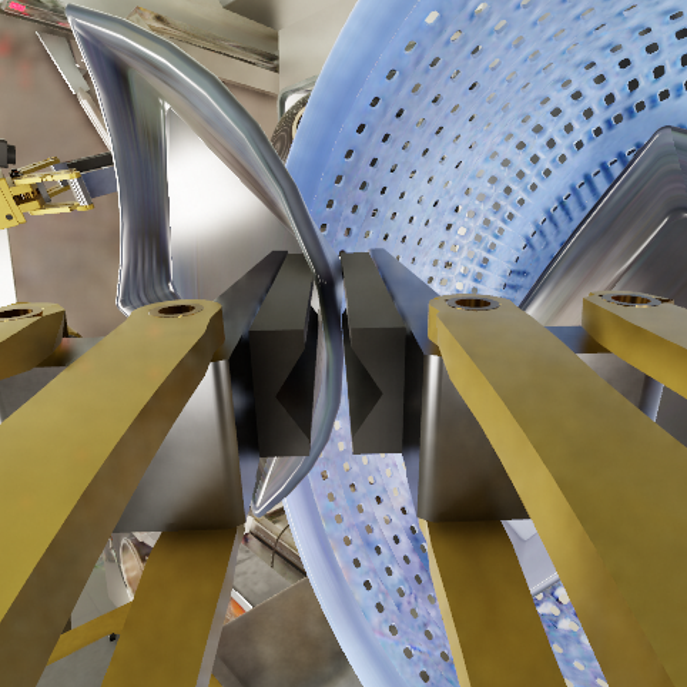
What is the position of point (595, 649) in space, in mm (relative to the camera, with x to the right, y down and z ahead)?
(10, 12, 19)

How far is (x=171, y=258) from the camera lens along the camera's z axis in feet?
0.770

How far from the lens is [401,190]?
0.265 metres

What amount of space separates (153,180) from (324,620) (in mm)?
520

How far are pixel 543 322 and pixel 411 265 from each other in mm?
93

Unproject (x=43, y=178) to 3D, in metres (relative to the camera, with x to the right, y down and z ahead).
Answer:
(-0.259, -0.141, 0.415)

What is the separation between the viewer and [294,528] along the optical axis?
0.266m

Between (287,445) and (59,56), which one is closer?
(287,445)

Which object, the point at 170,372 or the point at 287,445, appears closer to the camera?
the point at 170,372

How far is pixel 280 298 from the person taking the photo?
0.082 metres

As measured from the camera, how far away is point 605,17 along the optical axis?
20.7 centimetres

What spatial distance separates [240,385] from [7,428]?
0.099 ft

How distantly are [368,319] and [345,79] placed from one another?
0.584 ft

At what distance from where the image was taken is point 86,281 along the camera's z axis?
839 millimetres

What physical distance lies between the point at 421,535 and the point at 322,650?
1.014 ft

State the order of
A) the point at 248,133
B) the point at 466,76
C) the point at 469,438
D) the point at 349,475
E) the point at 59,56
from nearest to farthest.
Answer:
the point at 469,438 → the point at 248,133 → the point at 466,76 → the point at 349,475 → the point at 59,56

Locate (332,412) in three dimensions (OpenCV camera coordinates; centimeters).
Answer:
(-0.3, 2.1, 14.3)

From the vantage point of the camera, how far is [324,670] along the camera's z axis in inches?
18.97

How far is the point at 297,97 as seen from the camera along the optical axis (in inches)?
33.81

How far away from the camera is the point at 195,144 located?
0.172m

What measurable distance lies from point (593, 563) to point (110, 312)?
37.90 inches

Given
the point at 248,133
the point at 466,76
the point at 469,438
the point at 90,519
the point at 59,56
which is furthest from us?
the point at 59,56
